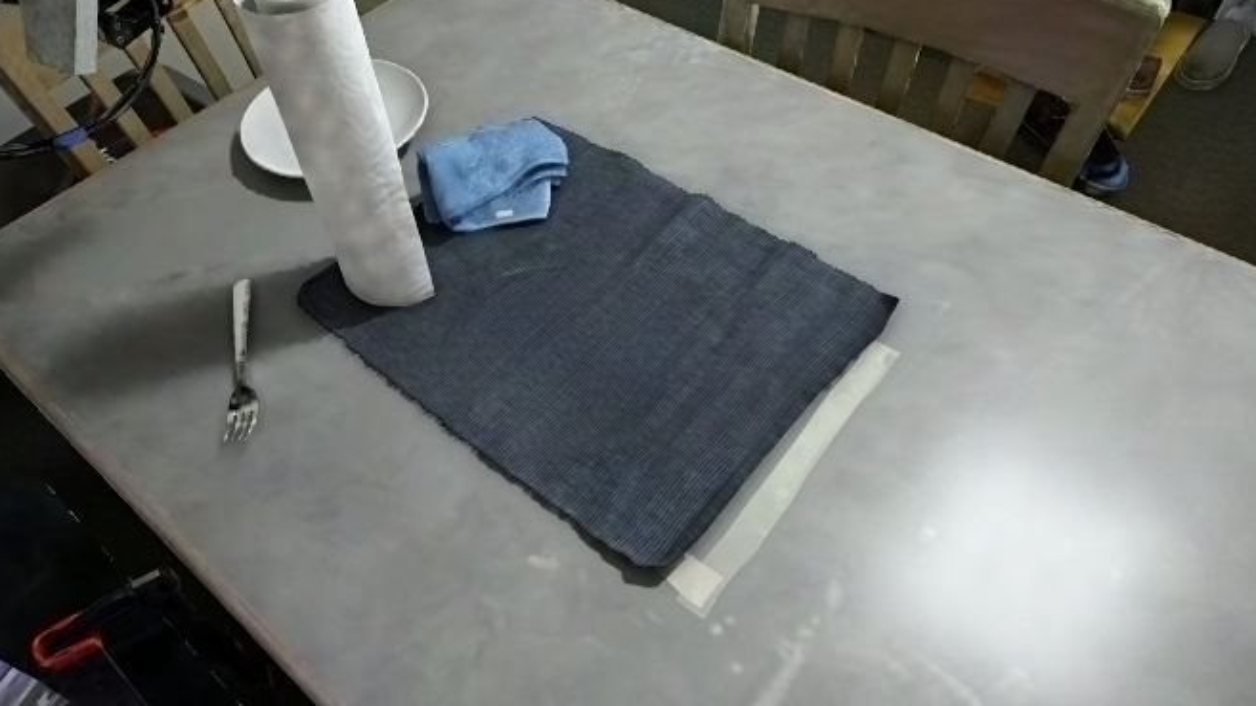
Q1. How wide should I open the fingers to get around the blue cloth at pixel <486, 173> in centimeters? Number only.
A1. 14.3

Q2. I'd like the distance from the camera to the silver fork at pixel <241, 406>. I need it in centimeters. Number only.
A2. 75.2

Q3. How far back from the lens is the blue cloth at pixel <486, 173> in centimeters? Number only.
A3. 86.4

